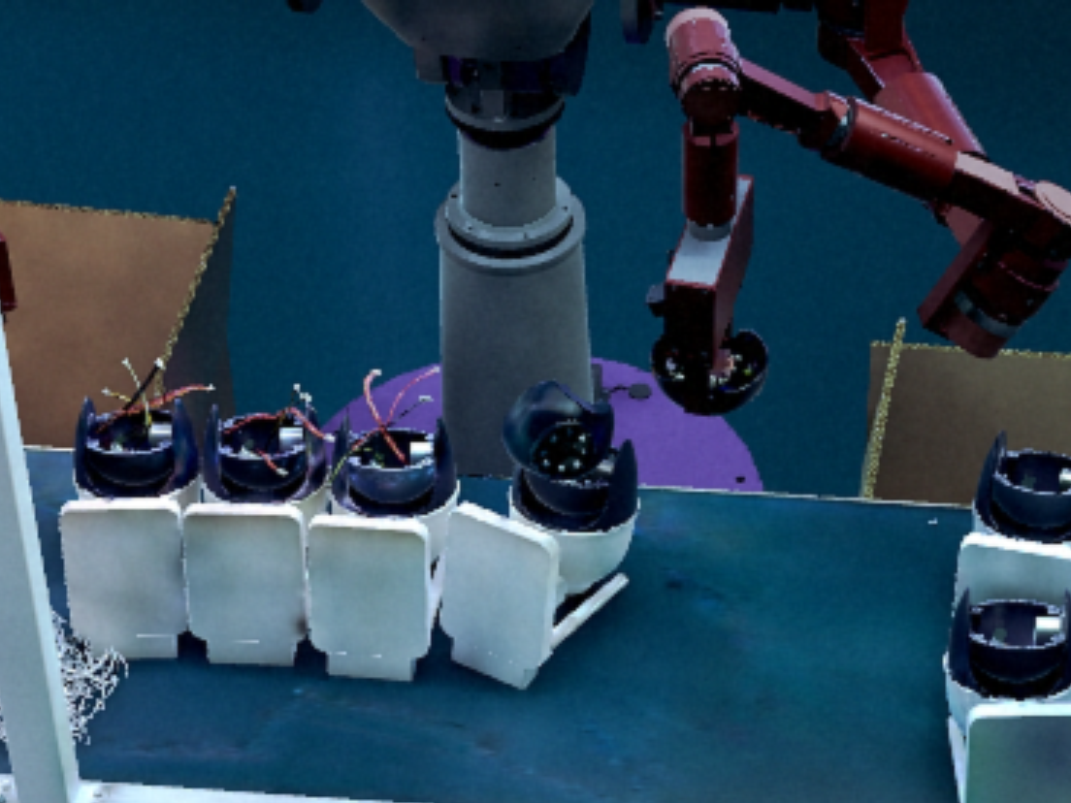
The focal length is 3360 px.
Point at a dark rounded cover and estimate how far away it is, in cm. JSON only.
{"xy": [749, 370], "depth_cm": 296.6}
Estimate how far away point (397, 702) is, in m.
3.043
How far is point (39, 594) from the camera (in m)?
2.797
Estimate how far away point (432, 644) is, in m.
3.097
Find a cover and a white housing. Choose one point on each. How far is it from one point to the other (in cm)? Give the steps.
Cover: at (563, 426), depth ≈ 299.4 cm
White housing: at (129, 551), depth ≈ 303.2 cm
Offset in the image plane ≈ 40.7 cm
Depth offset = 303.2 - 299.4 = 3.8 cm
Total distance = sqrt(offset in the image plane^2 + depth offset^2) = sqrt(40.7^2 + 3.8^2) = 40.9 cm
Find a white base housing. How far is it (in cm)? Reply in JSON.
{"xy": [405, 528], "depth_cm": 298.1}
